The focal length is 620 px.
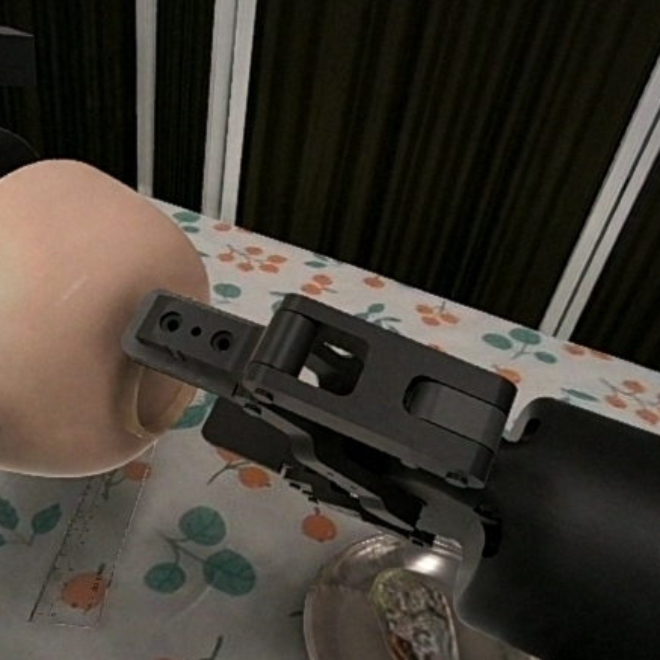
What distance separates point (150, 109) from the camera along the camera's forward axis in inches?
51.97

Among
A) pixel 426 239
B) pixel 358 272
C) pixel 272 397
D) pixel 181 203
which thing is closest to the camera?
pixel 272 397

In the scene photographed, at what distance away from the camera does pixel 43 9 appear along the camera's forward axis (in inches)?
46.96

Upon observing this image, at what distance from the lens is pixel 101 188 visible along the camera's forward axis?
0.208 metres

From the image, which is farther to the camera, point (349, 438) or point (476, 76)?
point (476, 76)

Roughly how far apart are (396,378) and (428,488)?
0.136 ft

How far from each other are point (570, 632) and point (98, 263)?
16.6cm

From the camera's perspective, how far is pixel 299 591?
37.1 cm

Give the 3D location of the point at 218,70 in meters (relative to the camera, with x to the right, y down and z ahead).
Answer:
(-0.166, -0.381, 0.939)

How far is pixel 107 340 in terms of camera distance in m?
0.187

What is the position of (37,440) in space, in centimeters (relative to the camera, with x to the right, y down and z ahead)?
(-9.2, 3.5, 18.8)

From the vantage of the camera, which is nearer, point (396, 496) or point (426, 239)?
point (396, 496)

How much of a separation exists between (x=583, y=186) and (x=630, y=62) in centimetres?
15.9

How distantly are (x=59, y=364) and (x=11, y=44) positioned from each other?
235 millimetres

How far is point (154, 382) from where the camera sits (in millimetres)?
220

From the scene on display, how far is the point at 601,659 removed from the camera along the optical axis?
0.159m

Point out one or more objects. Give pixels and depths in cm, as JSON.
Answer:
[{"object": "clear plastic ruler", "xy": [79, 564], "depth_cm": 35.4}]

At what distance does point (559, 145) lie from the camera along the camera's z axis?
89.9 cm
